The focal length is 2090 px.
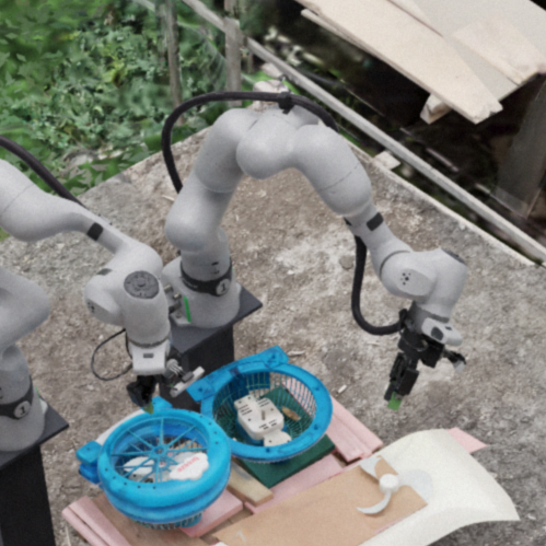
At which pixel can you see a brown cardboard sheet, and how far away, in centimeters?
[336,520], 441.8 centimeters

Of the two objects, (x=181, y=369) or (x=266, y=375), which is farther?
(x=266, y=375)

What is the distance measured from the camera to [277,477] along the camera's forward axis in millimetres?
4538

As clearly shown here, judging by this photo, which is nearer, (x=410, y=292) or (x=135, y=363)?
(x=135, y=363)

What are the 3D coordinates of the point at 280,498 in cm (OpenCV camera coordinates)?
(1.7, 48.8, 450.8)

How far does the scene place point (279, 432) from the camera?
457.0 centimetres

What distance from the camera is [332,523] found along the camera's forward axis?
4.412 meters

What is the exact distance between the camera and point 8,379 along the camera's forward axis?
442.4 cm

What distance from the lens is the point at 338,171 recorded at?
14.073 feet

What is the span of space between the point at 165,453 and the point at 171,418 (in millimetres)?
110

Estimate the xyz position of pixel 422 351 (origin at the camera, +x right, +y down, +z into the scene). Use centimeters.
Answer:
(31.8, 16.7, 442.5)

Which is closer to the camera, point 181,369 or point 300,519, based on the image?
point 181,369

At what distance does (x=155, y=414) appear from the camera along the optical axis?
14.663 ft

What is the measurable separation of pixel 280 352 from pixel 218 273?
0.768ft

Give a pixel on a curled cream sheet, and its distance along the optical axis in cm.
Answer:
(476, 489), 453.1 cm

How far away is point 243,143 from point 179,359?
1.518 ft

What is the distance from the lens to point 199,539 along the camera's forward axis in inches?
174.47

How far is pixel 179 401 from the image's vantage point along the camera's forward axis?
5.047 meters

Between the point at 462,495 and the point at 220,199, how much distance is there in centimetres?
83.2
